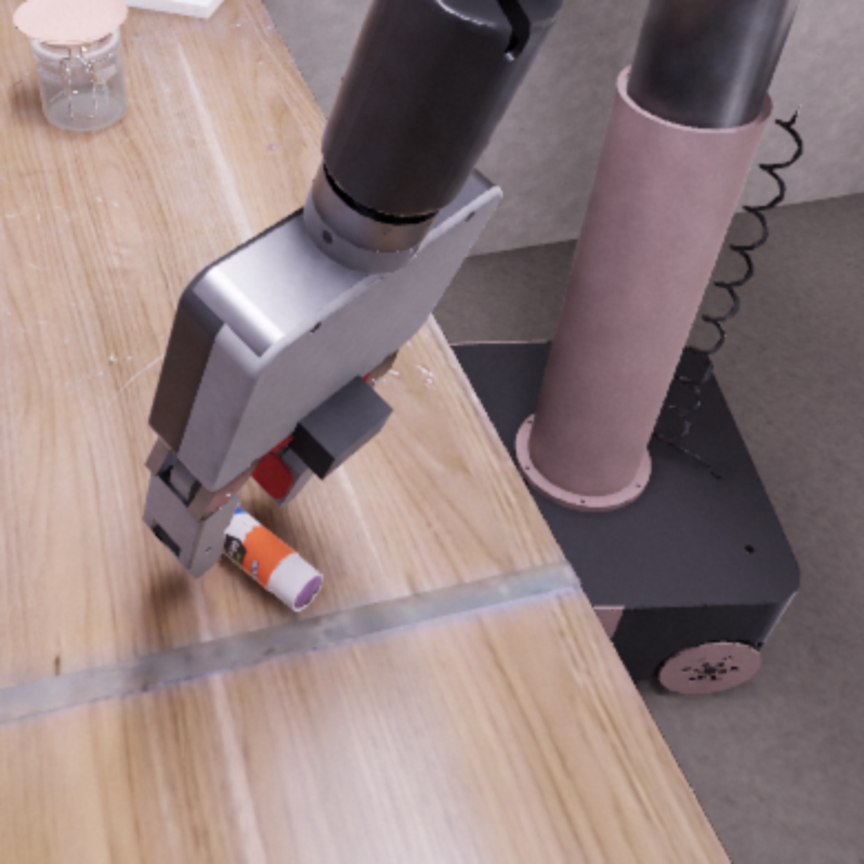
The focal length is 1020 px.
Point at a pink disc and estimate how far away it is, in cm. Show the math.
Location: (63, 27)
Edges: (13, 16), (126, 16)
Span in the image = 126 - 13 = 113 px
Actual span: about 9.9 cm
Distance = focal length * actual span / span in the image = 1020 * 9.9 / 113 = 89.4 cm
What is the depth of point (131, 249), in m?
0.824
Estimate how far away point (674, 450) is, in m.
1.489
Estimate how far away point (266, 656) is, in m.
0.564
